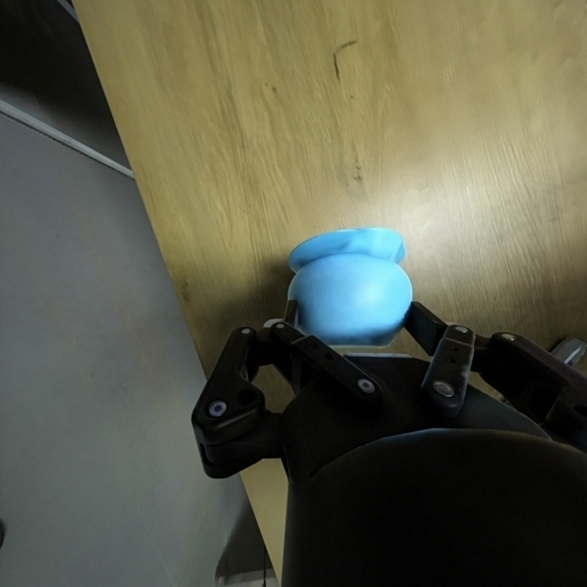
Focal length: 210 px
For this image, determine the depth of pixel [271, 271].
25.9 cm.
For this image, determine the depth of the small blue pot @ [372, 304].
13.1 cm.
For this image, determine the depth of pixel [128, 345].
57.2 cm.
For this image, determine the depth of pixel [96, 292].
53.3 cm.
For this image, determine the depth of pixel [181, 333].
79.3 cm.
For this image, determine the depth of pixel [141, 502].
48.8 cm.
